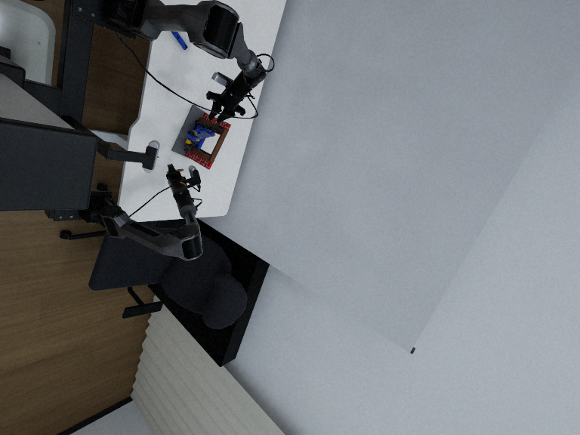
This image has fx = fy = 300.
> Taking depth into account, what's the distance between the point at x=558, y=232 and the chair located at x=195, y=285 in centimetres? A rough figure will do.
180
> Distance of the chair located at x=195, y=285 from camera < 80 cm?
no
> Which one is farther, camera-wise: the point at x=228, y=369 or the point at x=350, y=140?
point at x=228, y=369
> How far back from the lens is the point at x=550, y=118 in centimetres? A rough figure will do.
106
